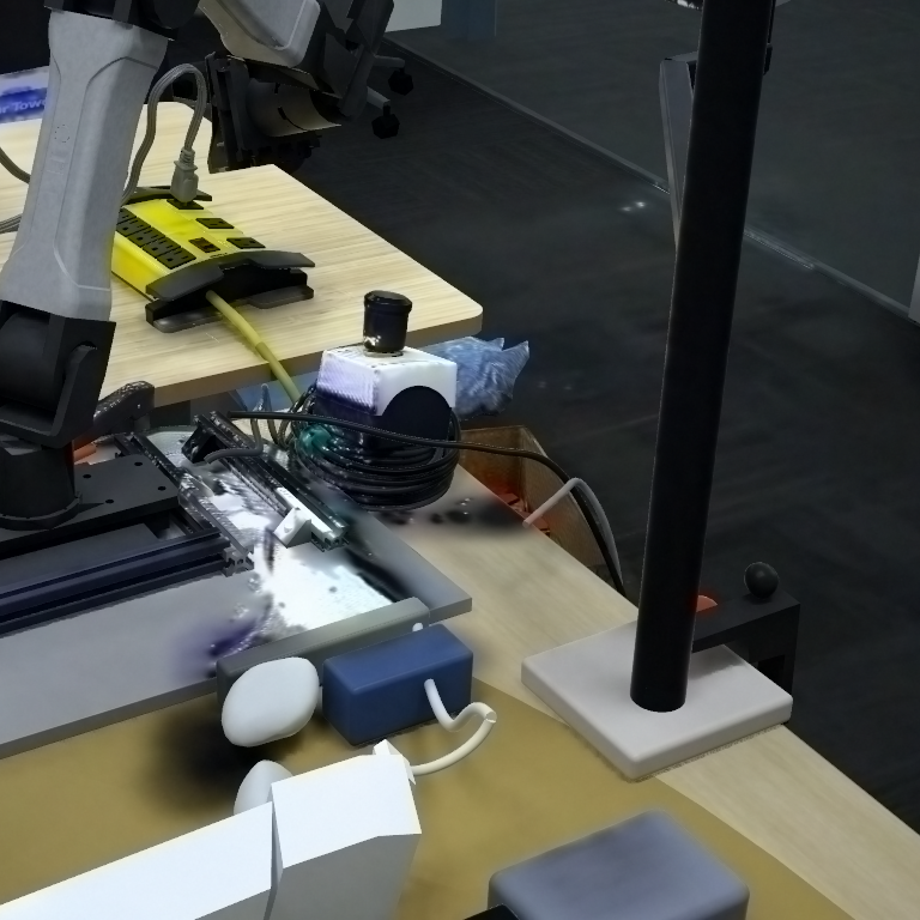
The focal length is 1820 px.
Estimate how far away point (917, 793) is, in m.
2.43
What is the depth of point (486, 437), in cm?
284.0
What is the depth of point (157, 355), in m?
1.57
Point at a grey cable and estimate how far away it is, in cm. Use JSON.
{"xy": [151, 128], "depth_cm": 168.5}
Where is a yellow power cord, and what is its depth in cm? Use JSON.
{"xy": [271, 357], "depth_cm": 156.8}
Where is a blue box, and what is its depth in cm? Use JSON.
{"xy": [386, 690], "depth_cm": 111.3}
